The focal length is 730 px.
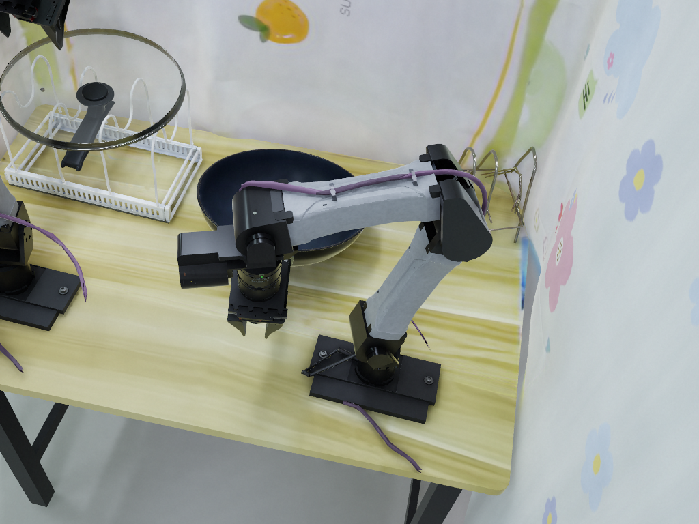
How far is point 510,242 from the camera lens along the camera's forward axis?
1415mm

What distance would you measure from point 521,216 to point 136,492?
1128 millimetres

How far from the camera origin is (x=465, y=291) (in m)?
1.325

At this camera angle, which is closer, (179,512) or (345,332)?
(345,332)

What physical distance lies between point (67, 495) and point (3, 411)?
449 millimetres

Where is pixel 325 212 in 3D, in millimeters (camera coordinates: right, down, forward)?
(-27, -57, 838)

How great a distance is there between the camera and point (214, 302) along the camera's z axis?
1248 millimetres

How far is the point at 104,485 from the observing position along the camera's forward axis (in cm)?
177.0

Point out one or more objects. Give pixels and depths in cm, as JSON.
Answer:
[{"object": "metal lid rack", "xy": [461, 159], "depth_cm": 139.8}, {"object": "white wire dish rack", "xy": [187, 150], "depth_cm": 144.7}, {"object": "clear glass lid", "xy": [101, 86], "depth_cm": 126.7}]

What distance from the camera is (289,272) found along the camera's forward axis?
3.387ft

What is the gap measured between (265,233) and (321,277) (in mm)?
482

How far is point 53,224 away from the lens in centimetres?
131.6

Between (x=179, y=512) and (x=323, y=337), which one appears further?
(x=179, y=512)

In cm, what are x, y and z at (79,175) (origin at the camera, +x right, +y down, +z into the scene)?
(-51.8, -16.7, 140.0)

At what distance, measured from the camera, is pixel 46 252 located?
127.5 cm

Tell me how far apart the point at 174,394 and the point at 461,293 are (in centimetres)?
53.4

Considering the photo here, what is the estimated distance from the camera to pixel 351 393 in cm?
115.4

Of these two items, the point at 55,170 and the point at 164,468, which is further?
the point at 164,468
